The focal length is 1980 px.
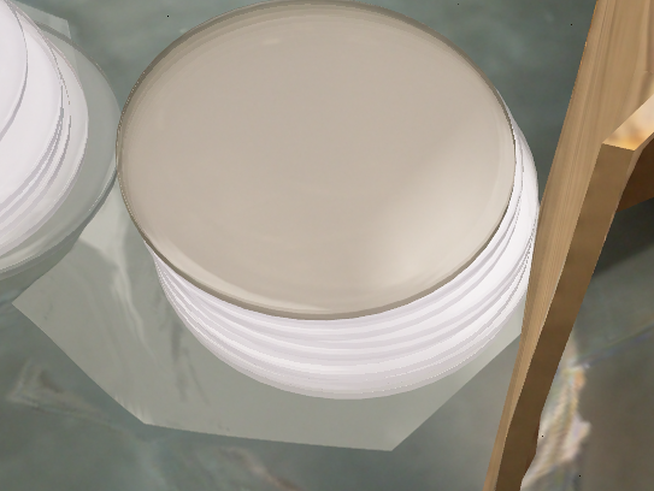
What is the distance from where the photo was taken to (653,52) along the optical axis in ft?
0.81

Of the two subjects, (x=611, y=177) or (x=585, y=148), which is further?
(x=585, y=148)

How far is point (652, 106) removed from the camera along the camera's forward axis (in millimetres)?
238

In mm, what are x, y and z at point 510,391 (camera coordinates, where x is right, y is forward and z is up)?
(33, 353, -26)

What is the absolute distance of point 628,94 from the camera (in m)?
0.25

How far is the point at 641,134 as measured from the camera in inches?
9.30

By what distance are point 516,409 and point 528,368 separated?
0.01 metres

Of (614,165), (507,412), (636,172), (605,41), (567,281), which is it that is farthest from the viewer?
(636,172)

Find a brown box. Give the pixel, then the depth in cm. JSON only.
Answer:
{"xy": [622, 90], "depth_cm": 25.9}

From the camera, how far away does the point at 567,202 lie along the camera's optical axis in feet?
0.95

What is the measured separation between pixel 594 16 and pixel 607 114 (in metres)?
0.10

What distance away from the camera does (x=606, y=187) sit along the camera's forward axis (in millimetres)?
243

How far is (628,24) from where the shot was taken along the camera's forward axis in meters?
0.27

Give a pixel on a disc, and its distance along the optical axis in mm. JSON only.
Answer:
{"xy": [258, 213], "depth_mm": 408}

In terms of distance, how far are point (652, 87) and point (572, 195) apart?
0.144 ft

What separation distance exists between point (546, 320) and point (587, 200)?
0.03 m

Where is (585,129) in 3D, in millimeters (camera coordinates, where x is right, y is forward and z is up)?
(38, 288, 17)

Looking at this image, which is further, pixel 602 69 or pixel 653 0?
pixel 602 69

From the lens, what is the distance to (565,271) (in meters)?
0.26
